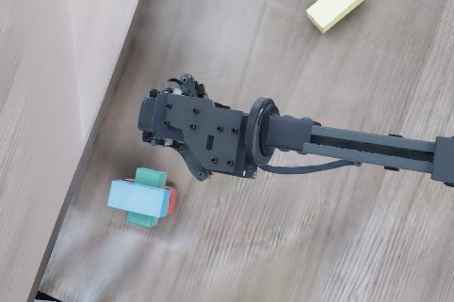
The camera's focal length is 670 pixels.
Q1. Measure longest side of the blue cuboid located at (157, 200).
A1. 2.5 inches

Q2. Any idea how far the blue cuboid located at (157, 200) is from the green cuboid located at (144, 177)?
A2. 1.7 inches

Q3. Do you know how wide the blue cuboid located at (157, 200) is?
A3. 1.2 inches

